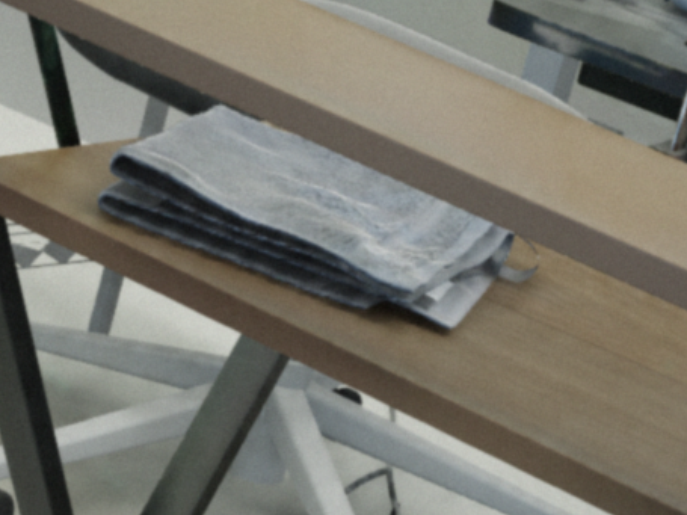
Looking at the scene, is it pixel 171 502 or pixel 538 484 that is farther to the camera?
pixel 538 484

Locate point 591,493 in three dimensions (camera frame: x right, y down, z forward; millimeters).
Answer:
(107, 102, 1273)

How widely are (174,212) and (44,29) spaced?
0.119m

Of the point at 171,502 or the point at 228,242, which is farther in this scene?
the point at 171,502

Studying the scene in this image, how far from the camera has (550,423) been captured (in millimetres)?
1312

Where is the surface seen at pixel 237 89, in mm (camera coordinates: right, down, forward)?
(-44, -70, 1232)

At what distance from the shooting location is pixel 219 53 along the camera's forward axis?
1.249 metres

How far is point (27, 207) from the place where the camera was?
1415 mm

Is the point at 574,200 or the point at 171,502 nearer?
the point at 574,200

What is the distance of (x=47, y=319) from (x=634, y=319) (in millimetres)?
1963

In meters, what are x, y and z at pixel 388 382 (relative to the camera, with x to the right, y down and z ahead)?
(0.020, 0.056, 1.320)

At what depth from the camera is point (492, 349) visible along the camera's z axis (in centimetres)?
139.0

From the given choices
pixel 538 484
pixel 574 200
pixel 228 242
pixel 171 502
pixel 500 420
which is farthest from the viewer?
pixel 538 484

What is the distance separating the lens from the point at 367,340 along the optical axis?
1.351 meters

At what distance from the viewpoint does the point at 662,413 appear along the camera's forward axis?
4.497 ft

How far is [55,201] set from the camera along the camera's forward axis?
1.418 meters

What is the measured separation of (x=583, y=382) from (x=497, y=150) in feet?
0.640

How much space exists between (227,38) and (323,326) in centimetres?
15.4

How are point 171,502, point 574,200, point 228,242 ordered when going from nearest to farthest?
point 574,200 → point 228,242 → point 171,502

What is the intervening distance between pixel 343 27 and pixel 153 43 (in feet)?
0.429

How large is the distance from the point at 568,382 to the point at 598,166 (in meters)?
0.164

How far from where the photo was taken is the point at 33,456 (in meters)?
1.615

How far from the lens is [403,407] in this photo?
1.317 metres
